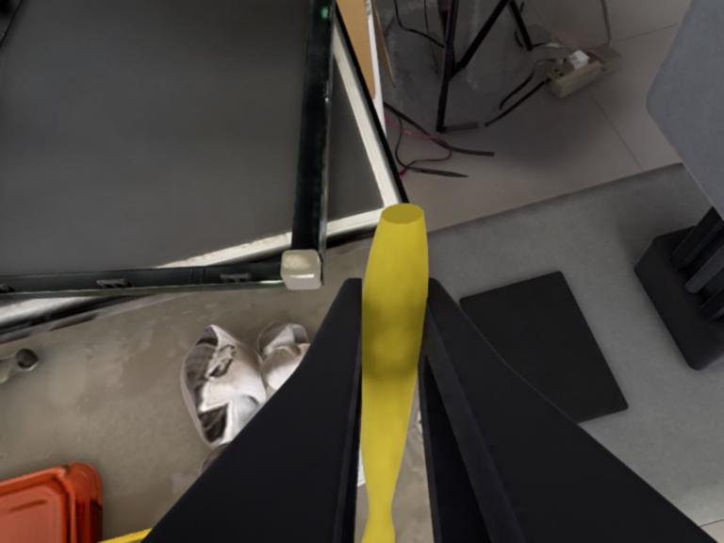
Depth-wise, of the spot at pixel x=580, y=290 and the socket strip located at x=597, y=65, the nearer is the spot at pixel x=580, y=290.
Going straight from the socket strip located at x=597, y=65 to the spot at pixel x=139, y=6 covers 39 inches.
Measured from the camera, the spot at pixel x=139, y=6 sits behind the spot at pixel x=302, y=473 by 15 inches.
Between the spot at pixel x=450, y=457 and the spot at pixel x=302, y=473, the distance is 2 inches.
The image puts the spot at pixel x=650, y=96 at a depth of 16 inches.
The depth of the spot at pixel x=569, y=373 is 26 inches.
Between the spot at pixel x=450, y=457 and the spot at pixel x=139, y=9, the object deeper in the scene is the spot at pixel x=139, y=9.
